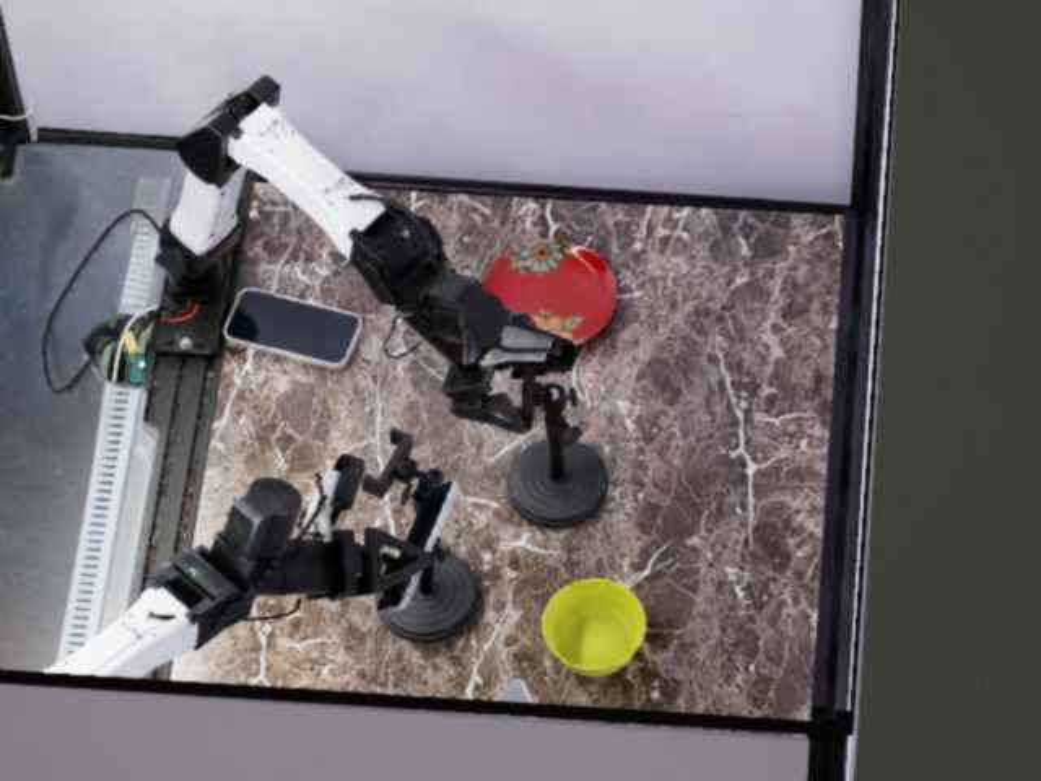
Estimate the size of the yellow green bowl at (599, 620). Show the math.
Actual span ~ 10.8 cm
Opposite edges: (559, 659), (629, 590)
Span in pixels = sqrt((629 - 559)**2 + (659 - 590)**2) = 98 px
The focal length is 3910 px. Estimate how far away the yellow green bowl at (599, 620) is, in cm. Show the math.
Distance from the camera = focal length * actual span / span in pixels = 3910 * 10.8 / 98 = 430.9 cm
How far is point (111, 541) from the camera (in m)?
4.396
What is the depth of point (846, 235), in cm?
461.8
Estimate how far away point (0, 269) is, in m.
4.603
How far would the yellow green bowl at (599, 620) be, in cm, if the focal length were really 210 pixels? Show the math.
Distance from the camera = focal length * actual span / span in pixels = 210 * 10.8 / 98 = 23.1 cm
